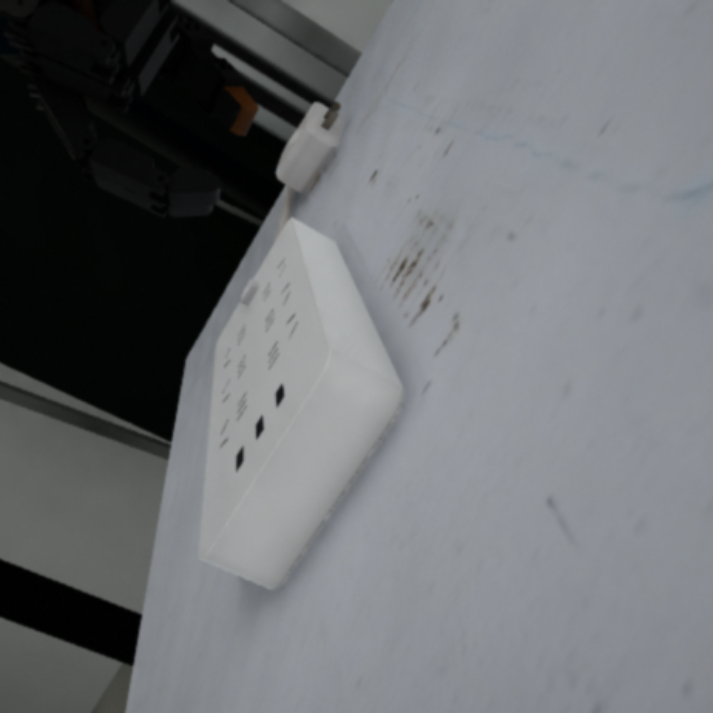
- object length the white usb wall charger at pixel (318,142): 7.0cm.
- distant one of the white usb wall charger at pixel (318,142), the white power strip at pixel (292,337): The white usb wall charger.
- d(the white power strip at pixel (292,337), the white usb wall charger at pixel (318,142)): 31.1cm.
